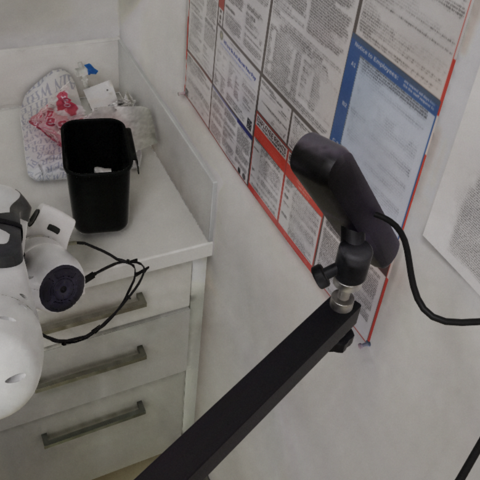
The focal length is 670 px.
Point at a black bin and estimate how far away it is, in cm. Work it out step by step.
Pixel: (103, 170)
Edges: (96, 118), (106, 232)
Span in pixels = √((106 − 96)² + (232 − 118)²) = 114 px
Physical span ≈ 23.7 cm
Depth = focal length × physical span / span in pixels = 670 × 23.7 / 114 = 139.3 cm
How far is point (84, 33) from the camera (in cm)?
165.6
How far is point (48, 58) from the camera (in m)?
1.638
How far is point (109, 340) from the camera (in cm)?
141.7
